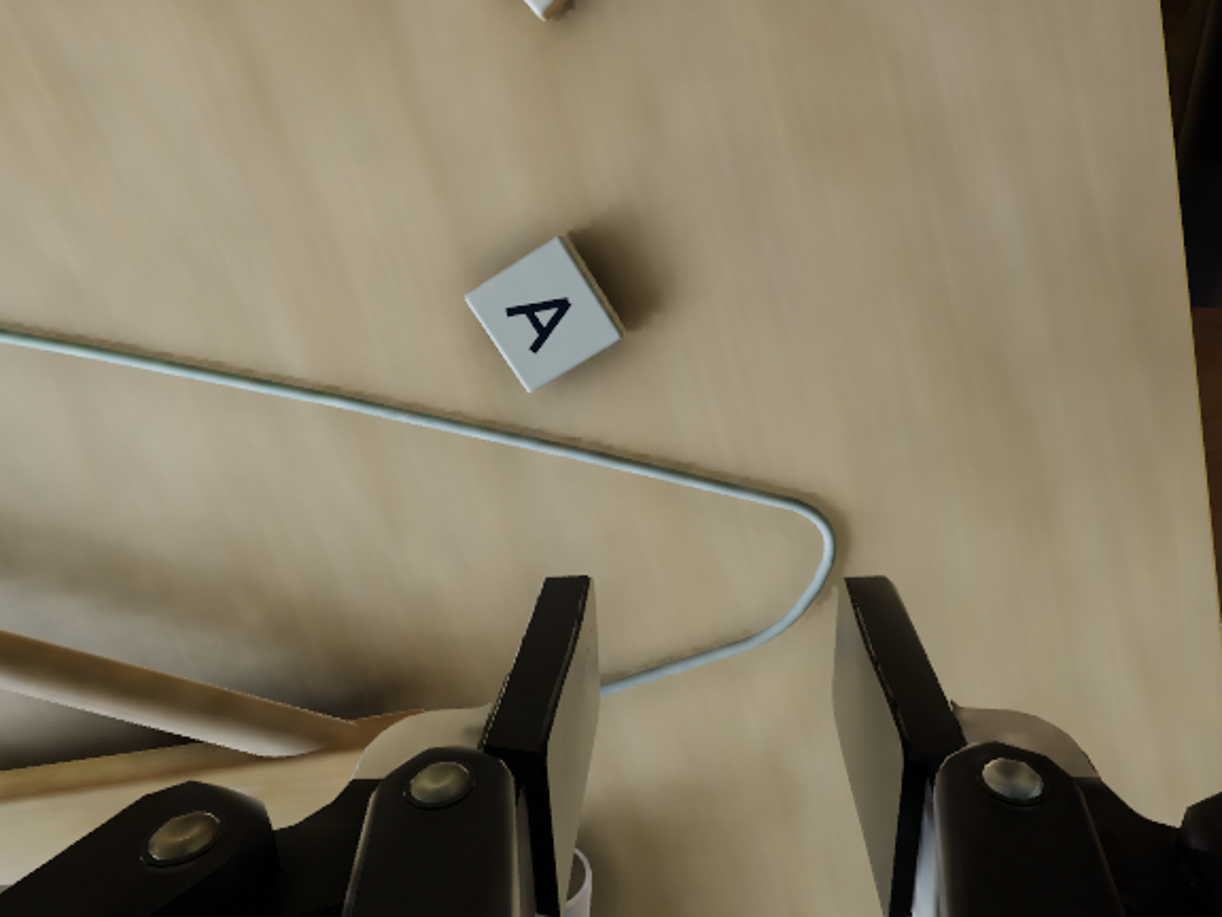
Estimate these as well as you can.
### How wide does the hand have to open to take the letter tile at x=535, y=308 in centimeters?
1.9 cm

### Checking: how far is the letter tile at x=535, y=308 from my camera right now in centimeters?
13.5 cm

